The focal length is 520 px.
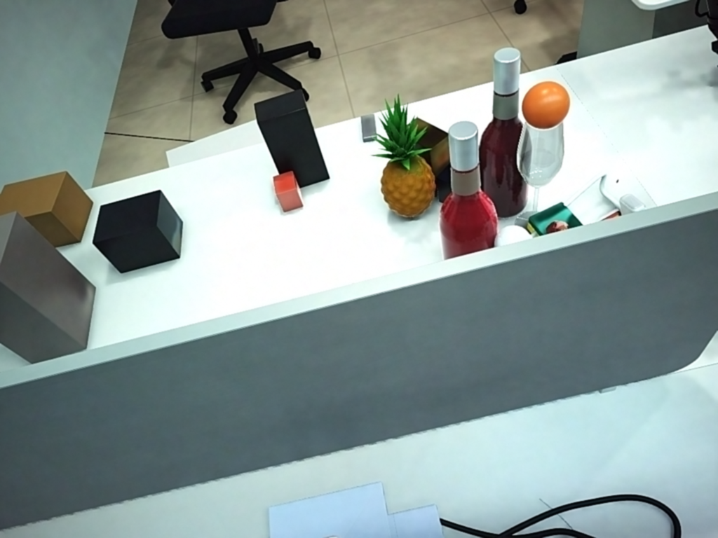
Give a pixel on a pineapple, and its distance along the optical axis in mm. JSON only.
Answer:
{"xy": [414, 185], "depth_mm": 837}

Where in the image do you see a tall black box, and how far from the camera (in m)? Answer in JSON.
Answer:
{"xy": [273, 122], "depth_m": 0.902}

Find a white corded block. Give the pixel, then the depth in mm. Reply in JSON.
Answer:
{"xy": [629, 199], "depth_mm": 788}

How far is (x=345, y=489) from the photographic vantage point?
2.170 feet

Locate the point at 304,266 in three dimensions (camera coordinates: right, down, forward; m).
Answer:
(-0.094, -0.004, 0.905)

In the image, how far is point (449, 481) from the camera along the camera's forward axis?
0.647m

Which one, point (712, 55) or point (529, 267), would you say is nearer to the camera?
point (529, 267)

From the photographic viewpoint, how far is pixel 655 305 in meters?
0.510

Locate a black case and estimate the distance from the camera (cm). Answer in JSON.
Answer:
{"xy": [118, 229], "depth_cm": 92.1}

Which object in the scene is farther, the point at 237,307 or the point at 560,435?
the point at 237,307

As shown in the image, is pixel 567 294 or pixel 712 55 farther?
pixel 712 55

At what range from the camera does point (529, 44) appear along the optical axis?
8.009 ft

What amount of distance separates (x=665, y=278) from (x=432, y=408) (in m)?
0.288

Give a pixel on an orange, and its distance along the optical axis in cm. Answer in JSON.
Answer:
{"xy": [546, 110], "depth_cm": 65.2}

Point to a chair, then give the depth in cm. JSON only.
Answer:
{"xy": [193, 20], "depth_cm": 218.1}

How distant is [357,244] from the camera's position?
911 millimetres

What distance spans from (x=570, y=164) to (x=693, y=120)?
0.235 meters

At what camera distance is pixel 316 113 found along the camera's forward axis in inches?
96.43

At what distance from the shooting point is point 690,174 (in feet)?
2.812

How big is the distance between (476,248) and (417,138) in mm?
205

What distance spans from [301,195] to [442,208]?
37.9cm

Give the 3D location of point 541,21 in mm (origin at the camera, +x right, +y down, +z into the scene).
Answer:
(887, -1204, 2536)

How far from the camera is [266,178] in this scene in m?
1.068
